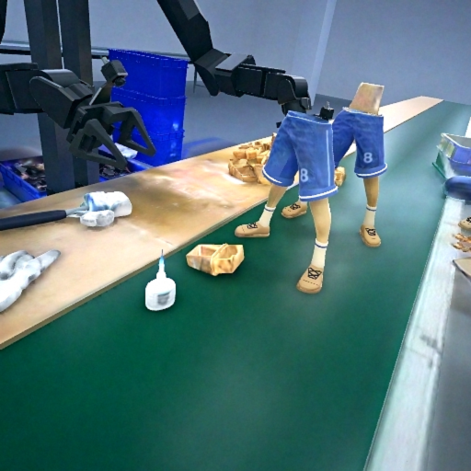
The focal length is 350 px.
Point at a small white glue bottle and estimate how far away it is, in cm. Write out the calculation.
Location: (158, 300)
Edges: (160, 267), (160, 310)
Size in the image = 310 − 267 = 43 px
Actual size ≈ 6.3 cm
Depth = focal length × actual size / size in the image = 350 × 6.3 / 43 = 51.3 cm
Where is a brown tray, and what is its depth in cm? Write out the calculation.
Location: (212, 260)
Edges: (186, 261), (243, 259)
Size in the image = √((243 − 186)² + (261 − 259)²) = 57 px
Actual size ≈ 9.7 cm
Depth = focal length × actual size / size in the image = 350 × 9.7 / 57 = 59.6 cm
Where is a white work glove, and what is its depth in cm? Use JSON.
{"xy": [17, 267], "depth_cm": 50.6}
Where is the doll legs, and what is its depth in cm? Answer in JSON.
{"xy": [301, 130], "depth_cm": 54.0}
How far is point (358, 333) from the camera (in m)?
0.52
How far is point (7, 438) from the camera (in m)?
0.33
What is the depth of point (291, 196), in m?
0.97
